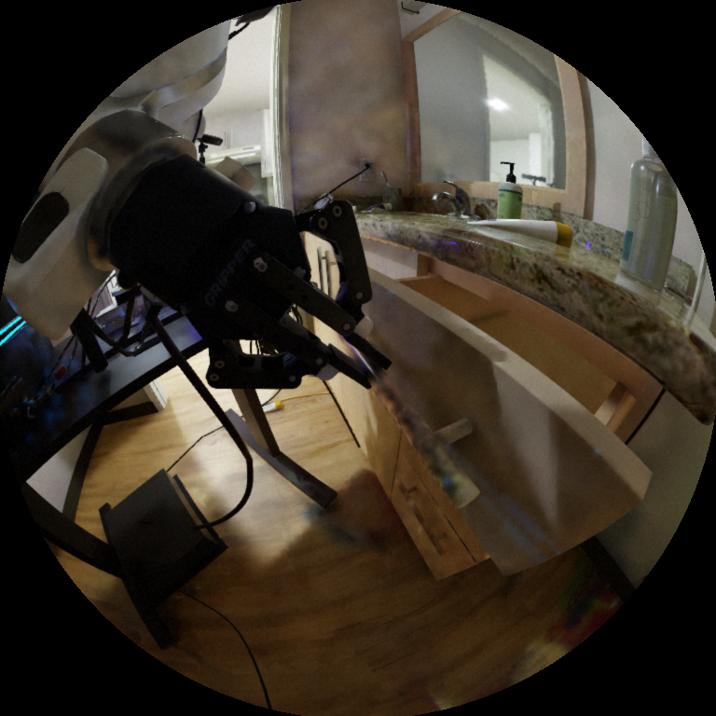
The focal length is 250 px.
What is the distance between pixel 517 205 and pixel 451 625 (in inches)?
45.42

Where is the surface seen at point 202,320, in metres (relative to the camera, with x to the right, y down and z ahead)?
(-0.084, -0.020, 0.116)

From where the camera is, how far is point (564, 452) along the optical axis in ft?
0.215

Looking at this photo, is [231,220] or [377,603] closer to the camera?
[231,220]

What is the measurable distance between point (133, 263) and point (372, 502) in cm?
89.1

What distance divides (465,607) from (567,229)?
0.928 metres

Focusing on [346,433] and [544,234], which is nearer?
[544,234]

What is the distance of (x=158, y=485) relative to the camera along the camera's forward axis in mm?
609

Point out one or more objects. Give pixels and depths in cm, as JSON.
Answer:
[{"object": "plastic bottle", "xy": [626, 269], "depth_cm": 13.1}, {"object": "soap bottle", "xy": [505, 202], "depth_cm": 46.6}, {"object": "white flat container", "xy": [536, 229], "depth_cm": 24.8}, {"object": "drawer", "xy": [439, 548], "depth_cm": 35.5}]

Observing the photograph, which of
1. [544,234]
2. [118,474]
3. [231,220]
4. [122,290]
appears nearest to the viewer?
[231,220]

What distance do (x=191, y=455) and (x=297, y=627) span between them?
2.742 ft

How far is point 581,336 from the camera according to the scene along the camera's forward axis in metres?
0.141

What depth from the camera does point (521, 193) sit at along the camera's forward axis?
1.437 feet

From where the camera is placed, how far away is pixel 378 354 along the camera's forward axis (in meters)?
0.156

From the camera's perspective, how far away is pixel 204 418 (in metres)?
1.090

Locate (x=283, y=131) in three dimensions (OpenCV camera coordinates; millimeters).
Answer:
(-302, -922, 689)

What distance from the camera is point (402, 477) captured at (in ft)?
1.792

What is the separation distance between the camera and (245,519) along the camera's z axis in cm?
68.8
